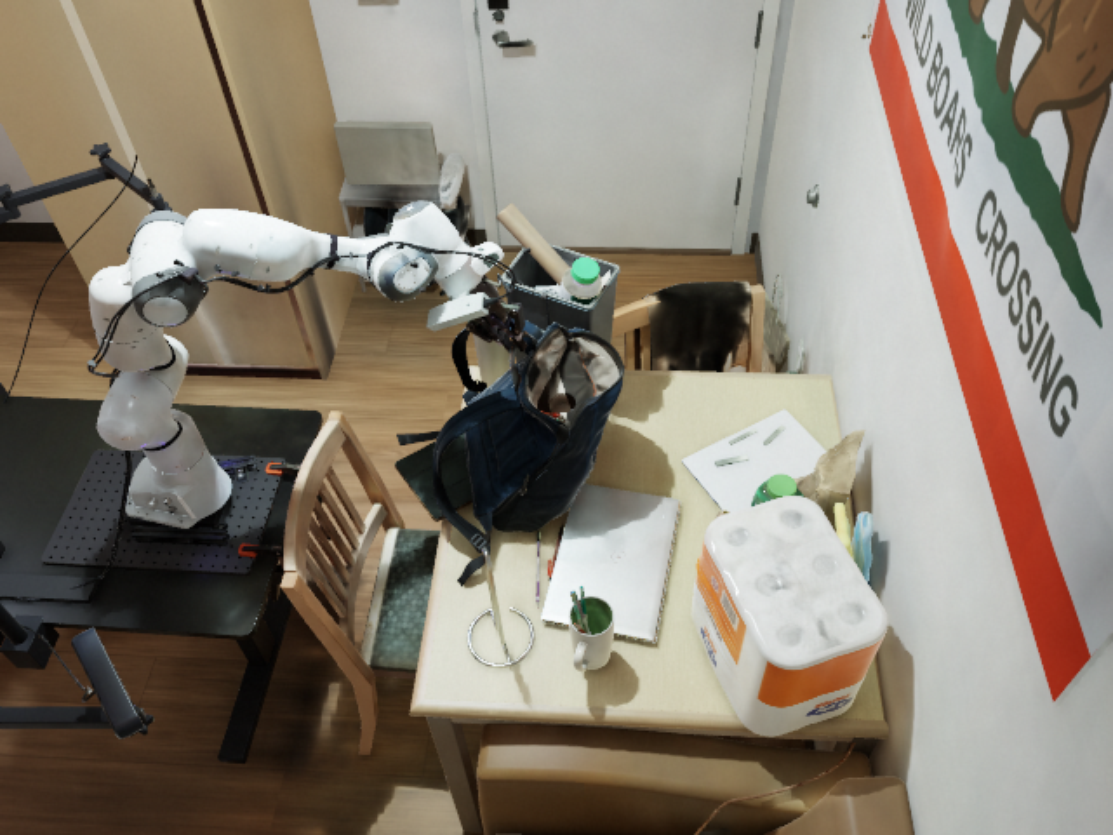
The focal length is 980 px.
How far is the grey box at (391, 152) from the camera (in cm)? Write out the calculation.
Real size: about 34.0 cm
Opposite edges: (339, 152), (436, 152)
Size in pixels = 436 - 339 = 97 px
Distance from the camera = focal length * real size / size in pixels = 980 * 34.0 / 97 = 343.5 cm
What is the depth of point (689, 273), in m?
3.781
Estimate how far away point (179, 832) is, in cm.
247.2
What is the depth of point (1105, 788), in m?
1.003
